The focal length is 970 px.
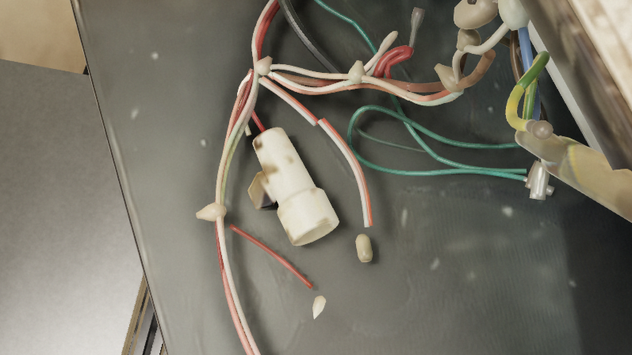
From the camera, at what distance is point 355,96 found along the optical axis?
0.420 meters

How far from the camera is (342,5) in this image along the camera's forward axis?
43.3 cm

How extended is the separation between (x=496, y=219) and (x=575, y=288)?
4.1cm

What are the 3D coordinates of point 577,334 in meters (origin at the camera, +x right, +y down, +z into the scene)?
(0.103, 0.062, 0.385)

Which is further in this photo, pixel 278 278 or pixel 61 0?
pixel 61 0

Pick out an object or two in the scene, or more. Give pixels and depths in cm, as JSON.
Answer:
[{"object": "white lamp socket", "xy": [280, 170], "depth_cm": 39.4}]

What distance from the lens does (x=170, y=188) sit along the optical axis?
41.6 centimetres

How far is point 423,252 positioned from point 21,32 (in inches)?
41.87

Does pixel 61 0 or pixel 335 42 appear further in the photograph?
pixel 61 0

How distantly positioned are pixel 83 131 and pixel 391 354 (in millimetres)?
624

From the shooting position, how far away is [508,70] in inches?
16.43

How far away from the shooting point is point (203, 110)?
1.394 ft

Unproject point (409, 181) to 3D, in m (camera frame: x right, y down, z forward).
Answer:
(0.039, 0.002, 0.408)

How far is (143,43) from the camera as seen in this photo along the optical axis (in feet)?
1.432

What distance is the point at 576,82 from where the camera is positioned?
0.203 meters

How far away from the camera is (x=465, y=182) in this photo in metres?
0.405

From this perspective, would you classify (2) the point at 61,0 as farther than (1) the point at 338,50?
Yes

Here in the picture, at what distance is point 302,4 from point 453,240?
127mm
